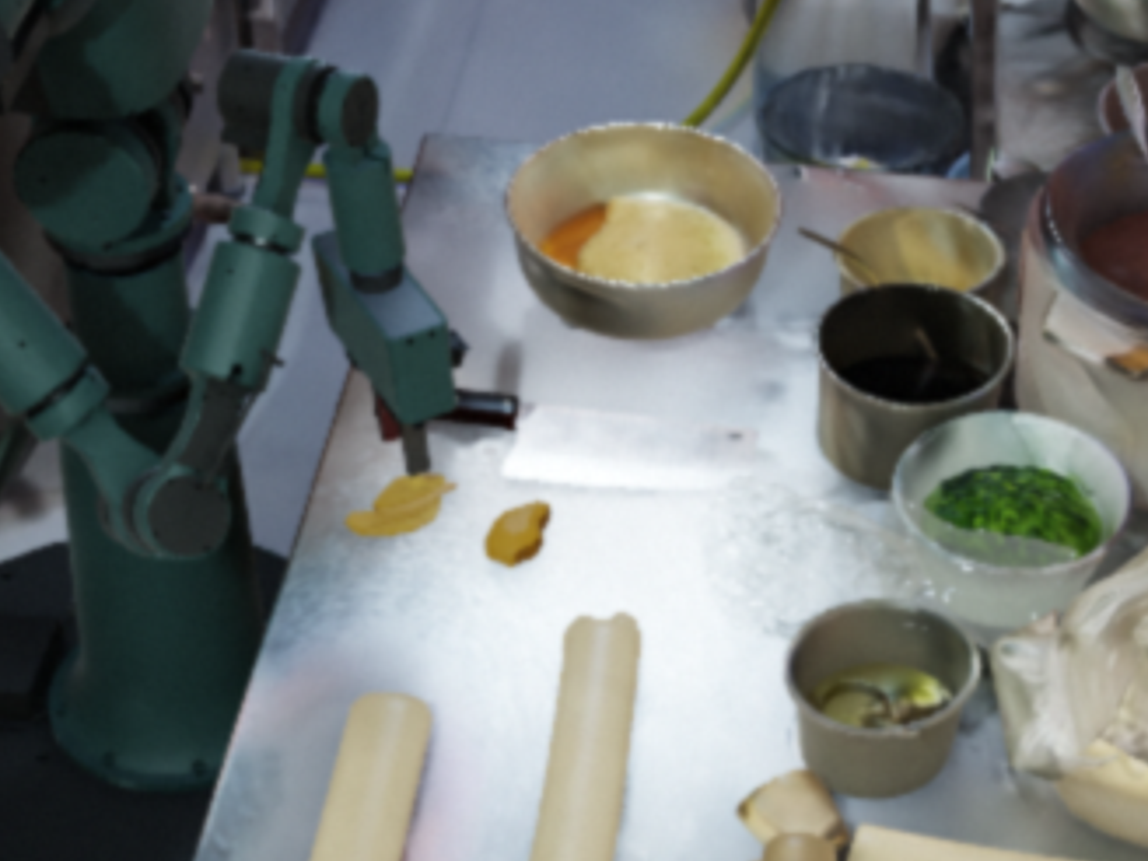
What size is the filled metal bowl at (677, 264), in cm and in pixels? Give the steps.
Real span ≈ 21.2 cm
Edge pixels: (515, 231), (776, 231)
Span in pixels = 776 - 515 = 261 px
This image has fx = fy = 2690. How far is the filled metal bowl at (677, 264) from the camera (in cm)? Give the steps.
Depth = focal length · real span / span in pixels = 2690 · 21.2 / 261 = 218.5 cm
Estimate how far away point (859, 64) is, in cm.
351.5
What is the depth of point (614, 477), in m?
2.040
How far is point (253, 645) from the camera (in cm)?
252.6
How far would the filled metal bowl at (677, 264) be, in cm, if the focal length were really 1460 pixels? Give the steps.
Depth = focal length · real span / span in pixels = 1460 · 21.2 / 261 = 118.6 cm
